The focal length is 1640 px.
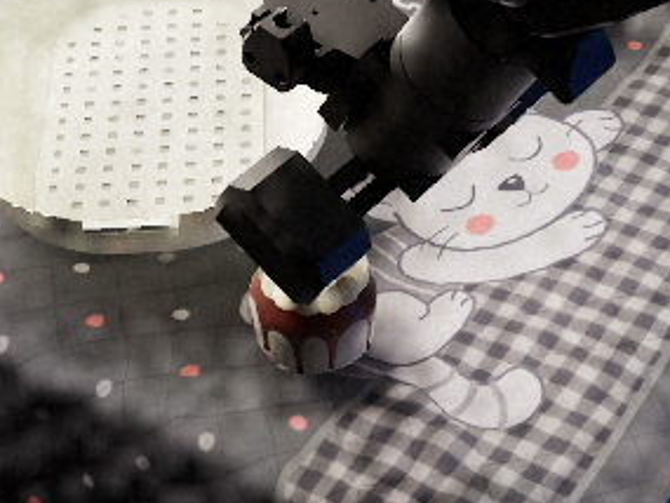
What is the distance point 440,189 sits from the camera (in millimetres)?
982

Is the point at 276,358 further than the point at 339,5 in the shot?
Yes

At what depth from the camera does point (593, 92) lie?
3.434 feet

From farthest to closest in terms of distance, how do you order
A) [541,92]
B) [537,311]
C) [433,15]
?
1. [537,311]
2. [541,92]
3. [433,15]

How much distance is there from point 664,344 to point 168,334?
0.27m

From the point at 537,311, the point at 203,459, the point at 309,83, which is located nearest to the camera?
the point at 309,83

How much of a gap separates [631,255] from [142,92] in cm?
32.7

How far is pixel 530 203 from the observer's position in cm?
97.1

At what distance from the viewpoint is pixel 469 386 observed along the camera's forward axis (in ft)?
2.86

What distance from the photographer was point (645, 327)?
0.90 metres

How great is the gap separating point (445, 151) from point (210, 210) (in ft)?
0.72

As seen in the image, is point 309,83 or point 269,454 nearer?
point 309,83

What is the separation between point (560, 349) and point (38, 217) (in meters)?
0.29

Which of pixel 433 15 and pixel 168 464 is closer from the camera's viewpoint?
pixel 433 15

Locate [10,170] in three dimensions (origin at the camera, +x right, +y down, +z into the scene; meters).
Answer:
(-0.194, -0.049, 0.994)

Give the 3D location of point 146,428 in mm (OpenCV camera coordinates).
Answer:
(-99, 93, 869)

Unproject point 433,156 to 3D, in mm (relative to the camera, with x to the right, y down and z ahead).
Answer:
(43, -42, 721)

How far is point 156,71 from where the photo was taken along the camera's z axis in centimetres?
106.2

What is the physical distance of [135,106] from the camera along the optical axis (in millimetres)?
1036

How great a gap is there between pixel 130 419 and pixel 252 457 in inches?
2.90

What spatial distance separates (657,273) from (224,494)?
27.6 centimetres

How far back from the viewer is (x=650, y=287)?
920 millimetres

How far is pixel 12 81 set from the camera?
104.7 cm
